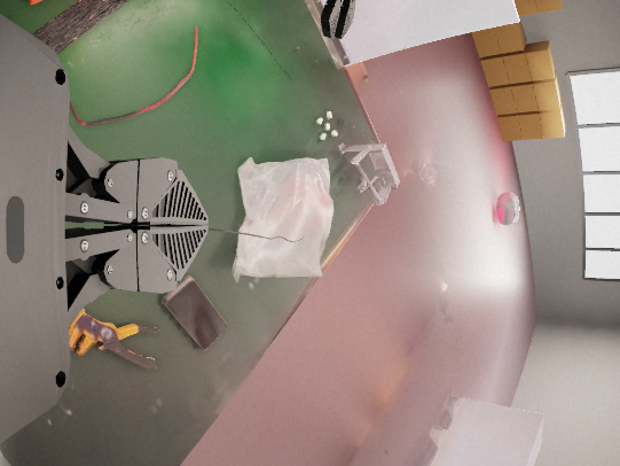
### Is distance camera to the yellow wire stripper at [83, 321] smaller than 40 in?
yes

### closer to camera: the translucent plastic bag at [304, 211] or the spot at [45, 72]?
the spot at [45, 72]

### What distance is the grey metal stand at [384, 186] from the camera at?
38.0 in

